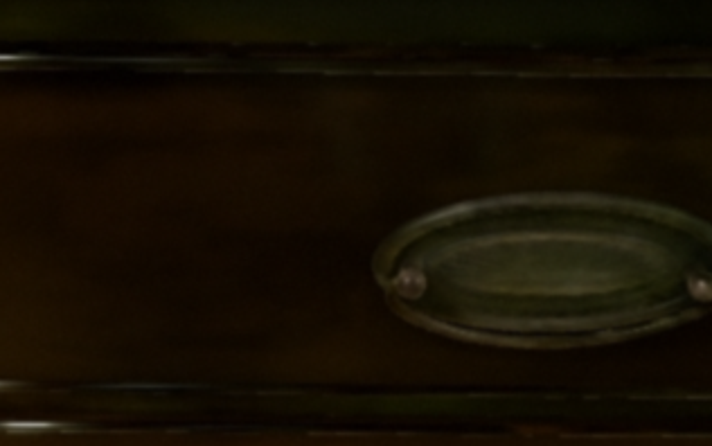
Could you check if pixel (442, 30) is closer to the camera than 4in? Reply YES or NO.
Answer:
NO
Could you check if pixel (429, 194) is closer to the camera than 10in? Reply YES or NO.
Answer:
YES
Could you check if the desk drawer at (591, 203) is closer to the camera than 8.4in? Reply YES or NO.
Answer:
YES
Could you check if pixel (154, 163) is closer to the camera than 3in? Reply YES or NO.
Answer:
NO
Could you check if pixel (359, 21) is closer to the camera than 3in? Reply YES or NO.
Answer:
NO
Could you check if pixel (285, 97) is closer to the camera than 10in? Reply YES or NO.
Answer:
YES
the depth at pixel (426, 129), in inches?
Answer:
6.2in
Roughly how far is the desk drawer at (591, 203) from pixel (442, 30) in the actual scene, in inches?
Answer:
2.5in
